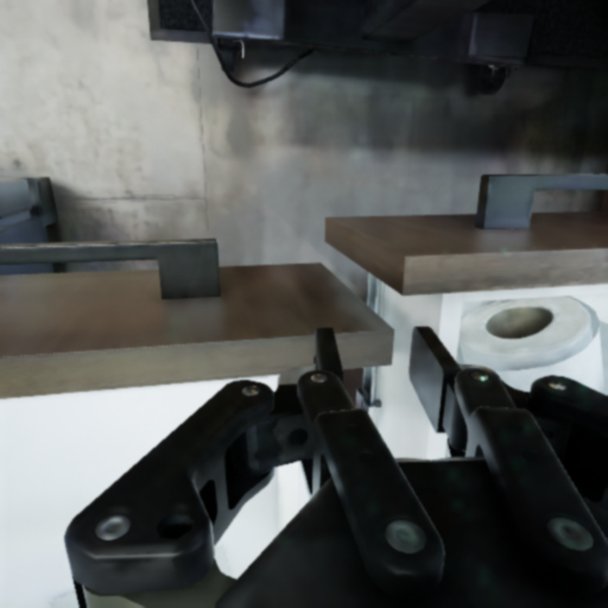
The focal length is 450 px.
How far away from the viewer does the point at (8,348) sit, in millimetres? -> ~196 mm.
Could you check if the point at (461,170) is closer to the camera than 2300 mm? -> Yep.
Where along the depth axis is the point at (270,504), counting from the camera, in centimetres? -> ~37.0 cm.
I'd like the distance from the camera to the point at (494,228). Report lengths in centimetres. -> ~29.2 cm.
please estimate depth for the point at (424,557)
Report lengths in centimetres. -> ~6.5 cm.
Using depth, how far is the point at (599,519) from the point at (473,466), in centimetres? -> ~2.2 cm.
